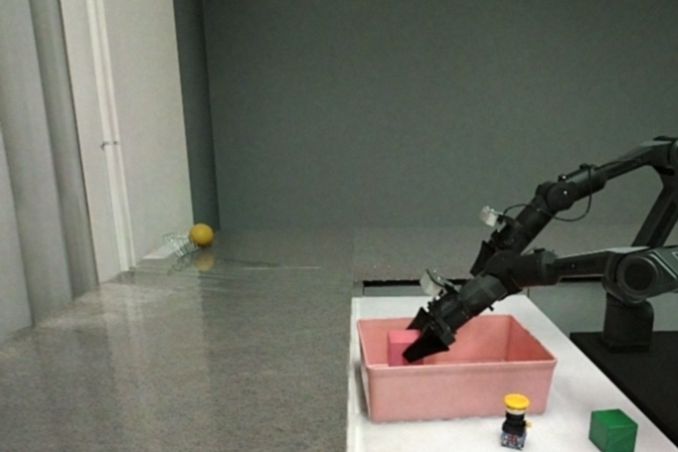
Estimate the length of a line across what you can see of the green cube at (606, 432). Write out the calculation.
Actual span ≈ 6.9 cm
Edge pixels: (588, 432), (637, 432)
Span in the image = 637 − 588 = 49 px
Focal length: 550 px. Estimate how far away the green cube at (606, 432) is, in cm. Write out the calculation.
Depth = focal length × actual span ÷ span in the image = 550 × 6.9 ÷ 49 = 77.4 cm
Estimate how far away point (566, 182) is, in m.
1.062
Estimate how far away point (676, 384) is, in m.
1.030
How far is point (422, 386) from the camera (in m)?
0.872
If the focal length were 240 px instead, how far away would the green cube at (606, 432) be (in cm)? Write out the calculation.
Depth = focal length × actual span ÷ span in the image = 240 × 6.9 ÷ 49 = 33.8 cm
